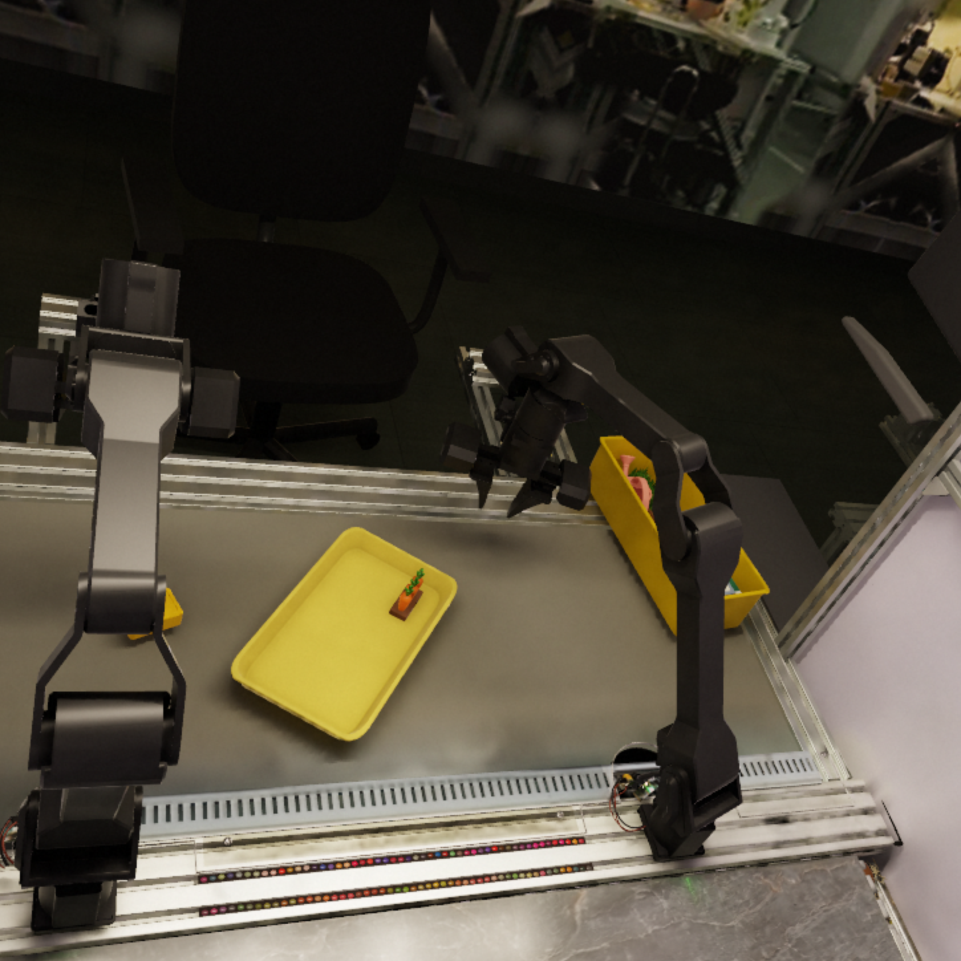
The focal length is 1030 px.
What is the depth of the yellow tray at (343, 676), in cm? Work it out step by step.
Actual span ≈ 16.0 cm
Opposite edges: (289, 594), (406, 670)
Span in pixels = √((406 − 289)² + (670 − 594)²) = 140 px
Distance = focal length × actual span / span in pixels = 1030 × 16.0 / 140 = 117.7 cm
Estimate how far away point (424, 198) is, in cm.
216.2
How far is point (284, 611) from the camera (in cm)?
116.3
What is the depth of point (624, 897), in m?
1.090
